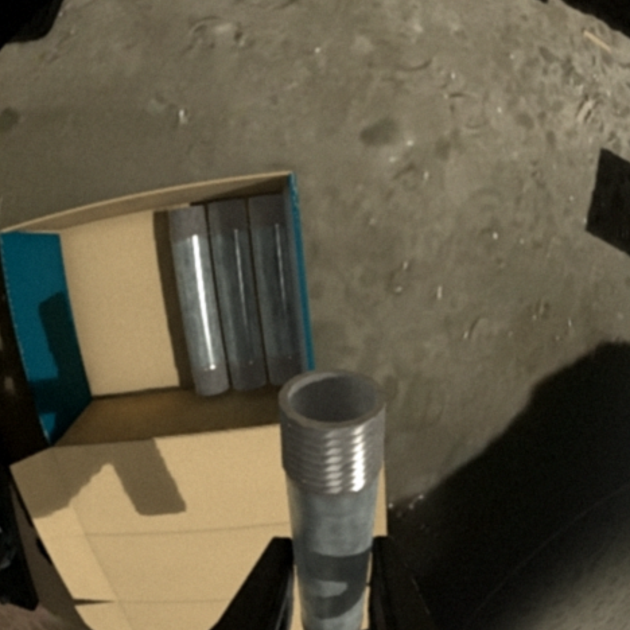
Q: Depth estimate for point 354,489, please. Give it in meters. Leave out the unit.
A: 0.068
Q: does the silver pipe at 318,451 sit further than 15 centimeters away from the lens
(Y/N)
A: N
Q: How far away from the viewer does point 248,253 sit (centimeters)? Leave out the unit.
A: 20.8
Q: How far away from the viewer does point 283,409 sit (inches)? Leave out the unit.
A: 2.7
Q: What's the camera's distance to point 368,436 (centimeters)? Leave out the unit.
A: 6.6
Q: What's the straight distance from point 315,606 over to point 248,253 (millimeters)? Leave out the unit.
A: 164
